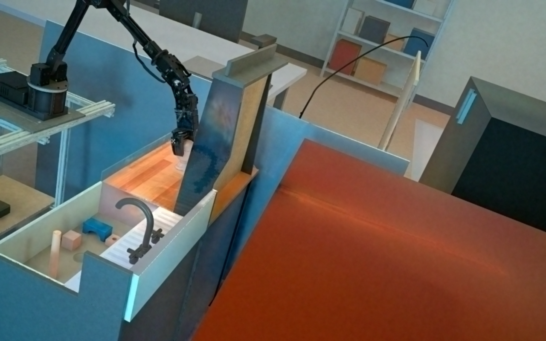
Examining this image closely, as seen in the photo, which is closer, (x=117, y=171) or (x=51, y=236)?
(x=51, y=236)

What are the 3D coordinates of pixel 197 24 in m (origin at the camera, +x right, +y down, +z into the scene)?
(-0.380, -0.735, 2.360)

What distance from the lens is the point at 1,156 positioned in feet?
5.42

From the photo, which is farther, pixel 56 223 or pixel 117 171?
pixel 117 171

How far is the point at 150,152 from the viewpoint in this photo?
1365 mm

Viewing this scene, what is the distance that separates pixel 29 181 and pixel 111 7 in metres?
1.21

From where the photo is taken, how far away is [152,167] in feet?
4.24

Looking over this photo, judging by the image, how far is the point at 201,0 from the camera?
2321mm

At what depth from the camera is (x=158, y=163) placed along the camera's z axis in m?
1.32

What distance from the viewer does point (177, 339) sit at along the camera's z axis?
4.389 feet

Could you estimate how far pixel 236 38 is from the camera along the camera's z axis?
92.77 inches

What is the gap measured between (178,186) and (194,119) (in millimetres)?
223

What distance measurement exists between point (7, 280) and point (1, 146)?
34.8 centimetres

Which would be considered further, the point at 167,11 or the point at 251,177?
the point at 167,11

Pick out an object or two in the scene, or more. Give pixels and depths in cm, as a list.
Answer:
- blue block (97,225): 110.7 cm
- wooden stick (55,237): 91.1 cm

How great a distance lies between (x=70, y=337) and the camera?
2.840 ft

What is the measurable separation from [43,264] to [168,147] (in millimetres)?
538

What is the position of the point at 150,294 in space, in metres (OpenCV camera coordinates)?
(-0.230, 0.233, 0.881)
